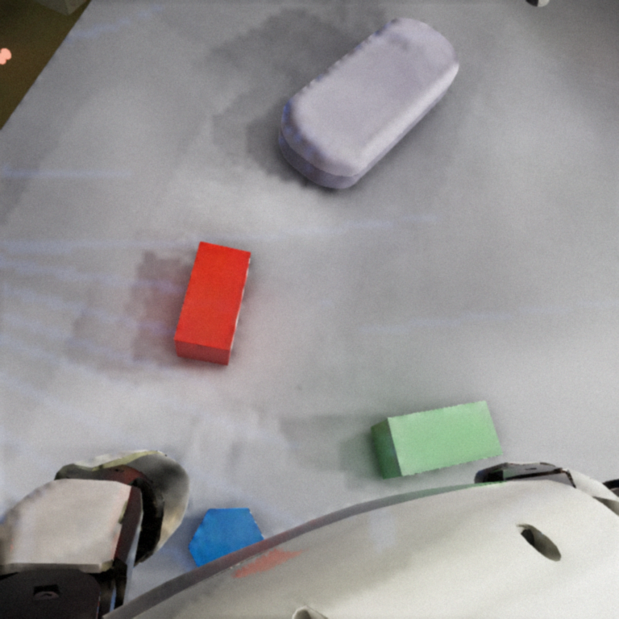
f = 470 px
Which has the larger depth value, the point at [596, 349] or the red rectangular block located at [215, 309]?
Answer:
the point at [596, 349]
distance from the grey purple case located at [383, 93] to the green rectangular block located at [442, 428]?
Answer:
0.223m or so.
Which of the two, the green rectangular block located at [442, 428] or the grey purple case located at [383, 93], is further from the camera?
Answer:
The grey purple case, it's more distant.
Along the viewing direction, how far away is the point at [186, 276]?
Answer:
Its depth is about 0.286m.
